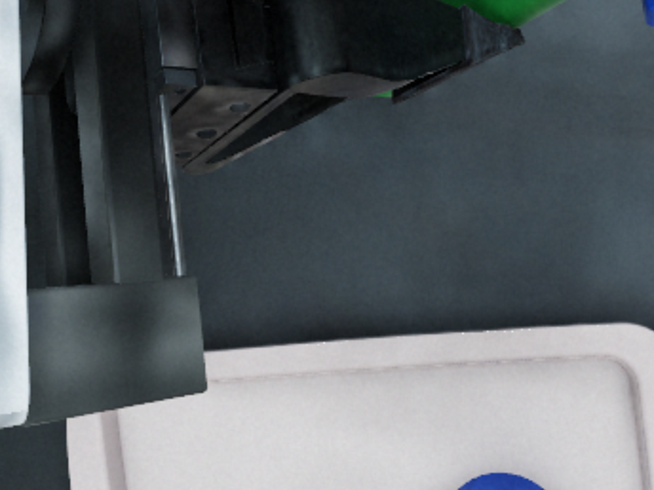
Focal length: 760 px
Depth reading at the spot at pixel x=345, y=71? Use cm. Tell me briefly.
Answer:
Seen from the camera, the spot at pixel x=345, y=71 lies at a depth of 10.8 cm.
Depth reading at the spot at pixel x=208, y=21? Use cm. Tell me briefly.
Answer:
Seen from the camera, the spot at pixel x=208, y=21 lies at a depth of 10.6 cm.
Depth reading at the spot at pixel x=234, y=276? Use cm. Tell me briefly.
Answer:
Seen from the camera, the spot at pixel x=234, y=276 lies at a depth of 29.0 cm.
Depth reading at the spot at pixel x=120, y=454? Use cm. Tell me briefly.
Answer:
Seen from the camera, the spot at pixel x=120, y=454 lies at a depth of 30.9 cm.
Depth reading at the spot at pixel x=432, y=31? Use cm. Tell me briefly.
Answer:
Seen from the camera, the spot at pixel x=432, y=31 lies at a depth of 13.3 cm.
